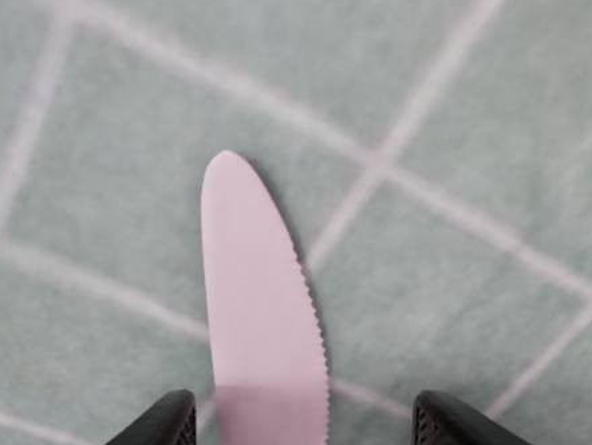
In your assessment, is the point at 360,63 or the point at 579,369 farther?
the point at 579,369

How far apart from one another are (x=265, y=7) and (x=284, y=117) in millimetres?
15

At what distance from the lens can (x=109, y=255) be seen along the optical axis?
0.317 ft

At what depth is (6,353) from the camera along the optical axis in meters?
0.10

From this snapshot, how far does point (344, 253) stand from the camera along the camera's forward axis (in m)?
0.10

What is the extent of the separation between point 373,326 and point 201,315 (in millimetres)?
30

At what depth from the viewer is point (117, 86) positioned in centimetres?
8.4

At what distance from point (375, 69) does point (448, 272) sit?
37 millimetres

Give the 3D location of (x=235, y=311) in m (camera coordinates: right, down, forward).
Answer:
(-0.010, 0.015, 0.099)

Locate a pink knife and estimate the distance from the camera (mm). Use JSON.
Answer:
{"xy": [241, 241], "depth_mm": 92}

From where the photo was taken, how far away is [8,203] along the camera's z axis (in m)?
0.09

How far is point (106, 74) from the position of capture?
8.3cm

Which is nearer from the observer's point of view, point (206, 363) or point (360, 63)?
point (360, 63)

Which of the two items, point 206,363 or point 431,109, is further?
point 206,363

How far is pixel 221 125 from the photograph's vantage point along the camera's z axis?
0.09m

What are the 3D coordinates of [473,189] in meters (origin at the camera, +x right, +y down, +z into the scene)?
(0.027, -0.005, 0.094)

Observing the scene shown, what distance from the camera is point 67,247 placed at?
96 mm
